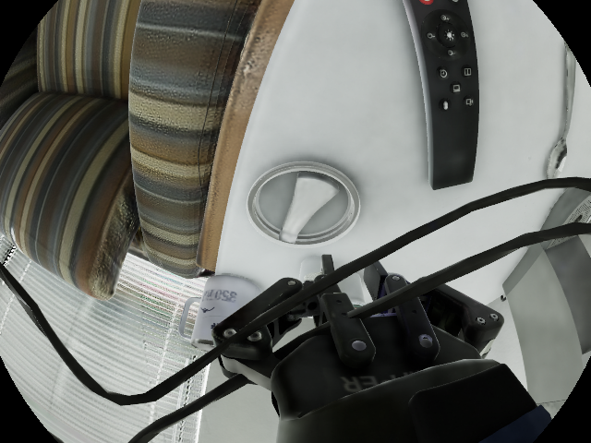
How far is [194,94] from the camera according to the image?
17.0cm

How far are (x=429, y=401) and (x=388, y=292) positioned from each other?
3.55 inches

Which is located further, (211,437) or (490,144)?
(211,437)

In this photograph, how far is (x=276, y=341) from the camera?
0.101 meters

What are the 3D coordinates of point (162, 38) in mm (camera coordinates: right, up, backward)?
(-117, 161, -125)

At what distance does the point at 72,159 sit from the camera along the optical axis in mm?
227

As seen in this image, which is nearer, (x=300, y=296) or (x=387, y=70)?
(x=300, y=296)

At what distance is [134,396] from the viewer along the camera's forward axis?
45 mm

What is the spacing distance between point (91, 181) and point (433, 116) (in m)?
0.416

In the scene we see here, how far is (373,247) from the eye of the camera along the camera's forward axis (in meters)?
0.228

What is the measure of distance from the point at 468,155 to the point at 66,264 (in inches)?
19.04

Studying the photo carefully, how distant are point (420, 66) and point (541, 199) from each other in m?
0.243

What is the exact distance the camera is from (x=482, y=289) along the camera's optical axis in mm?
312

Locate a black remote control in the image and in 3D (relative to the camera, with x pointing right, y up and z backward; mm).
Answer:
(451,56), at (86, 91, -78)

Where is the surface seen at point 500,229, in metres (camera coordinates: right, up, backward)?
(0.252, -0.010, -0.194)

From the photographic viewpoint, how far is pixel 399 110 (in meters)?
0.123

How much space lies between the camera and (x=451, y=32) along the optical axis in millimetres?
68

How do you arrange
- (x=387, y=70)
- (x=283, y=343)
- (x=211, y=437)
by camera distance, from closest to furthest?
(x=387, y=70), (x=211, y=437), (x=283, y=343)
